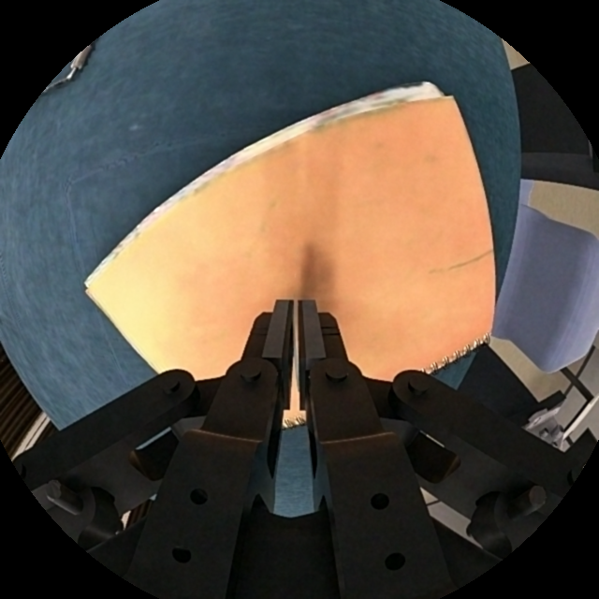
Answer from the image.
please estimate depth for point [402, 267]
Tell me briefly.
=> Around 9.6 cm.
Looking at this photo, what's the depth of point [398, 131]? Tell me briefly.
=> Maybe 6.9 cm.
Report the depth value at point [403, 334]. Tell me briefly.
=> Its depth is about 11.2 cm.
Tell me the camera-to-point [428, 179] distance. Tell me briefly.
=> About 7.8 cm.
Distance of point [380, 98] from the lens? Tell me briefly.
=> Roughly 6.3 cm.
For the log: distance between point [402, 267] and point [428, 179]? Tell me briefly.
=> Looks like 4.2 cm.
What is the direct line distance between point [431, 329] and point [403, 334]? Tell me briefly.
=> Straight line: 1.8 cm.
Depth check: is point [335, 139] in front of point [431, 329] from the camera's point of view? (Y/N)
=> Y
